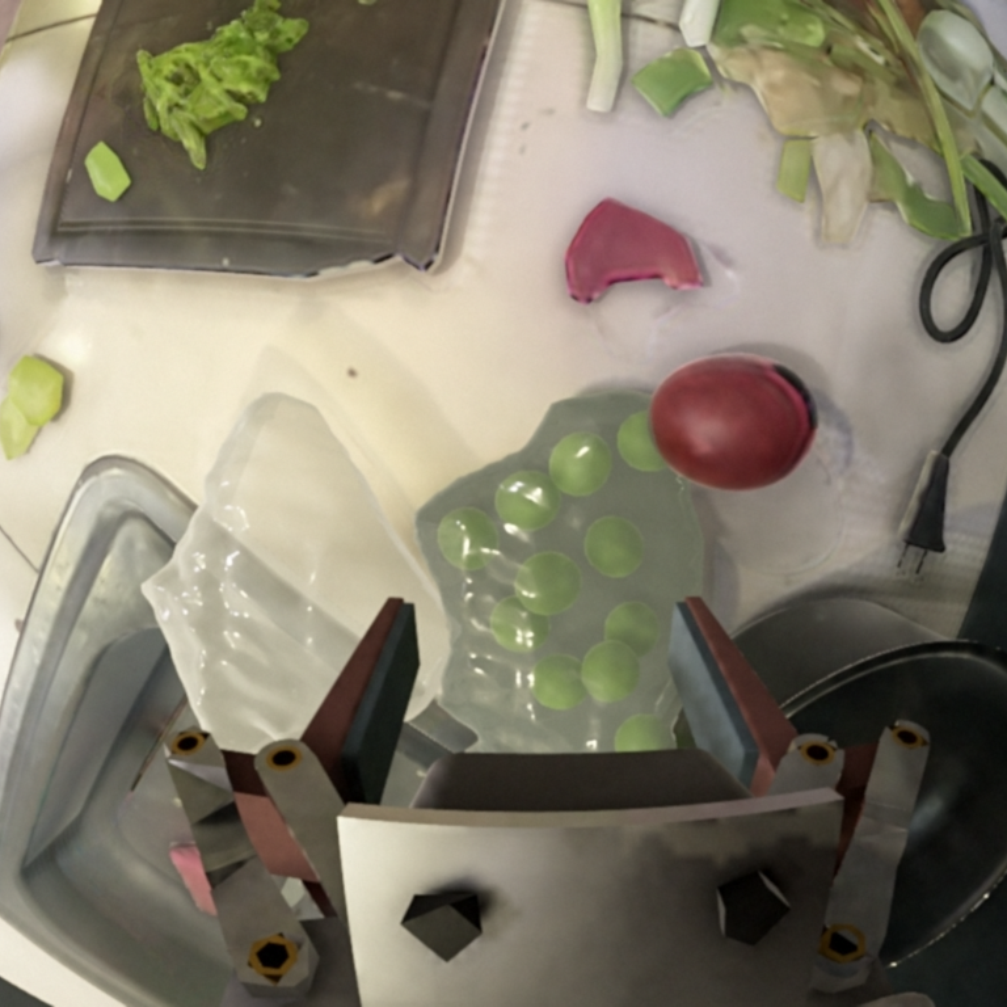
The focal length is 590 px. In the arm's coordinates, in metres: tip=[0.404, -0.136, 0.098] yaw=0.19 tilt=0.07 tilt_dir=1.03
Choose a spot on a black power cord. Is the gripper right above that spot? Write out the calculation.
Black power cord: pixel (926, 519)
Where the gripper would land: (534, 550)
Offset right in the image ~ 0.200 m
Offset up in the image ~ -0.002 m
Image right, in the arm's axes = (cos(yaw), sin(yaw)) = (cos(0.19), sin(0.19)) = (0.982, 0.189)
Image up, in the arm's axes = (-sin(yaw), cos(yaw)) = (-0.189, 0.982)
Move = offset right * image right + offset up * image up = 0.200 * (0.982, 0.189) + (-0.002) * (-0.189, 0.982) = (0.197, 0.036) m
Goal = tip + move = (0.404, -0.136) + (0.197, 0.036) = (0.601, -0.100) m
Distance to move = sqrt(0.197**2 + 0.036**2) = 0.200 m
Lined up (within 0.02 m)? 0.200 >= 0.02, so no
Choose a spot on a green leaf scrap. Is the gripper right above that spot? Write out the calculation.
Green leaf scrap: pixel (909, 193)
Where the gripper would land: (534, 550)
Offset right in the image ~ 0.185 m
Offset up in the image ~ 0.160 m
Image right, in the arm's axes = (cos(yaw), sin(yaw)) = (cos(0.19), sin(0.19)) = (0.982, 0.189)
Image up, in the arm's axes = (-sin(yaw), cos(yaw)) = (-0.189, 0.982)
Move = offset right * image right + offset up * image up = 0.185 * (0.982, 0.189) + 0.160 * (-0.189, 0.982) = (0.151, 0.192) m
Goal = tip + move = (0.404, -0.136) + (0.151, 0.192) = (0.555, 0.056) m
Distance to move = sqrt(0.151**2 + 0.192**2) = 0.244 m
Lined up (within 0.02 m)? 0.244 >= 0.02, so no
